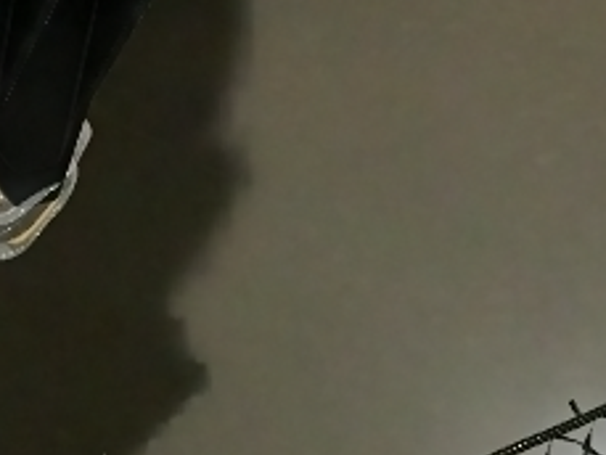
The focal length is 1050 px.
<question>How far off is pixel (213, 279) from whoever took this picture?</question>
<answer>14.1 inches</answer>
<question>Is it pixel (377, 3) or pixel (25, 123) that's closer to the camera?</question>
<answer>Pixel (25, 123)</answer>
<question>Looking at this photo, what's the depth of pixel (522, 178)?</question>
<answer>14.1 inches</answer>
